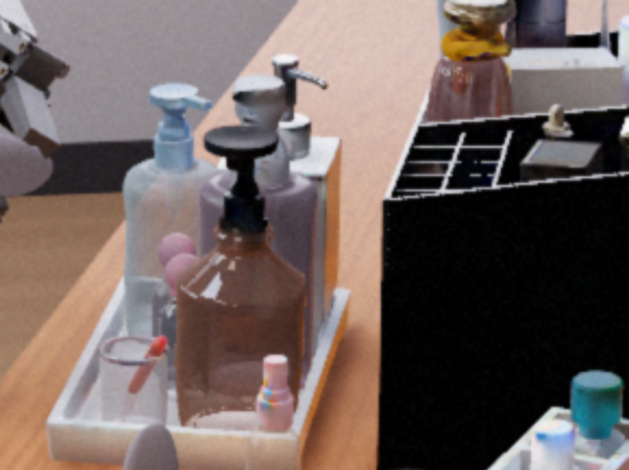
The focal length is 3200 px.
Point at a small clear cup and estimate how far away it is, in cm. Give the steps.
Position in the image: (144, 386)
Edges: (100, 380), (167, 380)
Size in pixels = 167 − 100 = 67 px
True size ≈ 4.1 cm
Distance from the camera = focal length × true size / size in pixels = 3200 × 4.1 / 67 = 195.8 cm
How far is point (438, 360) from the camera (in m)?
1.899
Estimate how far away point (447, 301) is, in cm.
188.1
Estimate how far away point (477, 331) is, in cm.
188.5
